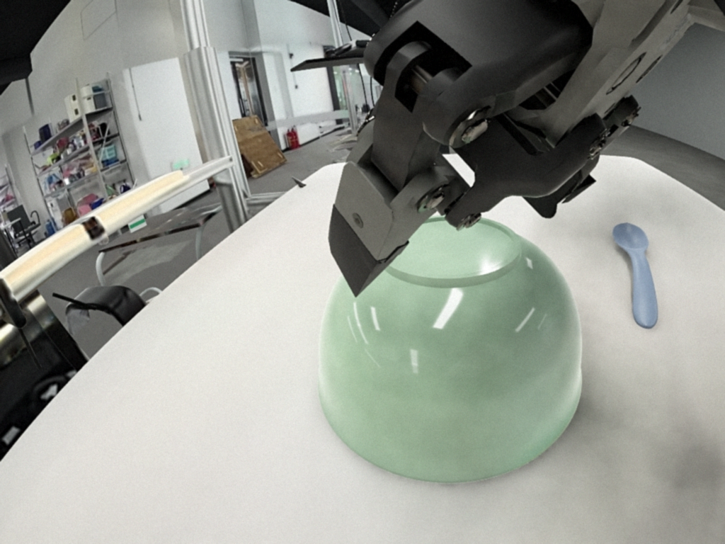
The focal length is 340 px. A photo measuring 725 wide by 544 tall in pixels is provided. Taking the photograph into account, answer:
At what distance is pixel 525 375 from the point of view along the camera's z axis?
0.110m

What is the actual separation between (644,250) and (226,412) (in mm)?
337

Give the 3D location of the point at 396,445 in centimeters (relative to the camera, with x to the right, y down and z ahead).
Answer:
(1.4, 7.0, 12.4)

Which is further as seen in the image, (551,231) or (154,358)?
(551,231)

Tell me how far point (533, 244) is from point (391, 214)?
0.112 meters

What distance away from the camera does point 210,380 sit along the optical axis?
7.73 inches

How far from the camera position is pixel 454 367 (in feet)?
0.364

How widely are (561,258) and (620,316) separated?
0.280 feet

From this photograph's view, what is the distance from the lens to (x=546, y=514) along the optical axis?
0.097 meters

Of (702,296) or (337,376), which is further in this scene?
(702,296)

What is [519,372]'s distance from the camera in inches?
4.30

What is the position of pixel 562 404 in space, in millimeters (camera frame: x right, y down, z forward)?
(86, 56, 122)

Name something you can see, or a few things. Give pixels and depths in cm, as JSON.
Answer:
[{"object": "blue spoon", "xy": [647, 304], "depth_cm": 17.5}]

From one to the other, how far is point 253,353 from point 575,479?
0.654ft

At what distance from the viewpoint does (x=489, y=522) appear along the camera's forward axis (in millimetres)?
102

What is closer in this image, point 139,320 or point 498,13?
point 498,13

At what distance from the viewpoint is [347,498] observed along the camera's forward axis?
0.123 metres

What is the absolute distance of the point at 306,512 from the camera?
11.8 centimetres
